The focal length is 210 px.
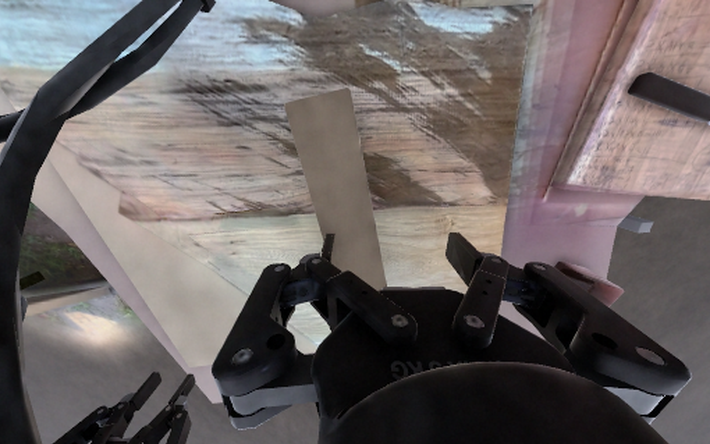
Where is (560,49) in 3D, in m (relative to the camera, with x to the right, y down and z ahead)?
(0.203, -0.171, 0.213)

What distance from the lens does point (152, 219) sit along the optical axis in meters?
0.257

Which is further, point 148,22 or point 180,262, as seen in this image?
point 180,262

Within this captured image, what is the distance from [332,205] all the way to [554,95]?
266 mm

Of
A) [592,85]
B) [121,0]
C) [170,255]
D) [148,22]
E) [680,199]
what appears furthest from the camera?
[680,199]

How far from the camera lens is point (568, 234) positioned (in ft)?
0.945

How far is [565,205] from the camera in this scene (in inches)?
10.74

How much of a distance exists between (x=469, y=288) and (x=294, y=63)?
0.769 feet

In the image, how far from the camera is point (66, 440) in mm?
227

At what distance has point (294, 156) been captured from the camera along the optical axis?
0.231m

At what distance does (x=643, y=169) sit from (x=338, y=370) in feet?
1.260

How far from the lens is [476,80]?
0.206 m

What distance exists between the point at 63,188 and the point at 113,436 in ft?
0.980

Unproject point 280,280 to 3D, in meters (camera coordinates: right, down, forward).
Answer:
(-0.036, 0.028, 0.100)

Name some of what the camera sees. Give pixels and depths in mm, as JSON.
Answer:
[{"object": "knife", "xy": [675, 102], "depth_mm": 204}, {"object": "brown rectangular block", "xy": [327, 127], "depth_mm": 158}]

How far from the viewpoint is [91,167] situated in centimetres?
23.4

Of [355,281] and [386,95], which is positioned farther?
[386,95]

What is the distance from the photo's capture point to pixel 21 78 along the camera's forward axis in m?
0.203
